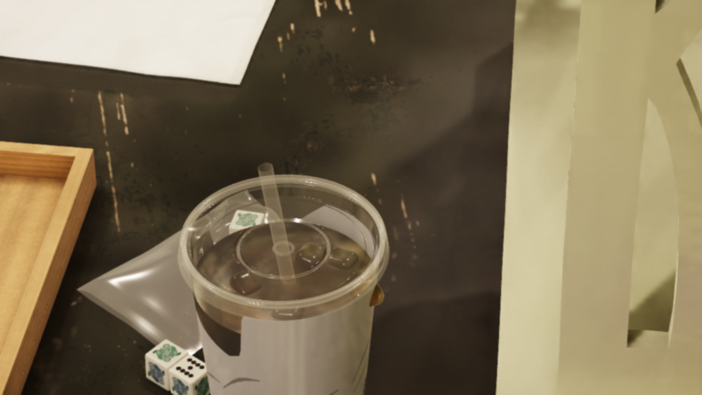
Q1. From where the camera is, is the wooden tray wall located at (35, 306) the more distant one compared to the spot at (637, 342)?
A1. yes

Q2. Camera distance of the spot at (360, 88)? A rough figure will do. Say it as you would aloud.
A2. one hundred forty centimetres

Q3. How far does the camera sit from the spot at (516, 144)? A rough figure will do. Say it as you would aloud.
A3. one hundred twenty-one centimetres

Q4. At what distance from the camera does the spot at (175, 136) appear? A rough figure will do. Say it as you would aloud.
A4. one hundred thirty-six centimetres

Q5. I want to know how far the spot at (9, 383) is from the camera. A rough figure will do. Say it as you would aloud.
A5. one hundred seventeen centimetres

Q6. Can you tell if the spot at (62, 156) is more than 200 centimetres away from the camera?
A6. no

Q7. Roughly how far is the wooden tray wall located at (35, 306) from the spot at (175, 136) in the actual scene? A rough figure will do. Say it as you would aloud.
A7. nineteen centimetres

